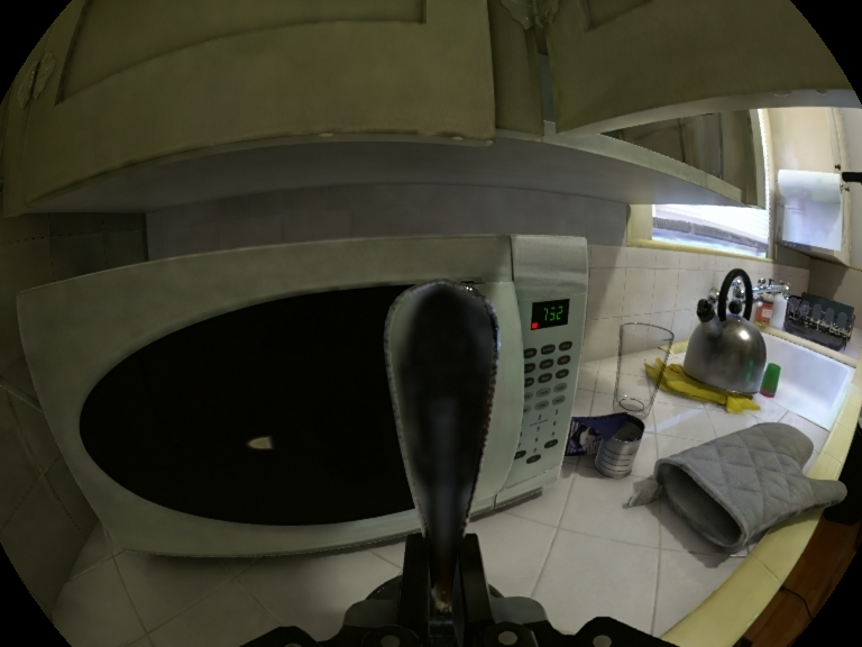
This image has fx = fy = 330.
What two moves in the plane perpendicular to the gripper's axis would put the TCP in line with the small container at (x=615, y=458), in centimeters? right: 20.6 centimeters / down: 8.7 centimeters
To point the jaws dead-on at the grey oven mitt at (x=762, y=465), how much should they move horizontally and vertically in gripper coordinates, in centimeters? right: 37.5 centimeters / down: 9.2 centimeters
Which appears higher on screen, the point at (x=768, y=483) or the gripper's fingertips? the point at (x=768, y=483)
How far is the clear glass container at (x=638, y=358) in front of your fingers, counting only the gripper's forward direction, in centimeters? 31.8 centimeters
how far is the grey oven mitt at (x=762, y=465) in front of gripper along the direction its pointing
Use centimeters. 12.7 centimeters
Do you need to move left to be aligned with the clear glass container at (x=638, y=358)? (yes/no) no
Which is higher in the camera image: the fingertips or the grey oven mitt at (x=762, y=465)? the grey oven mitt at (x=762, y=465)
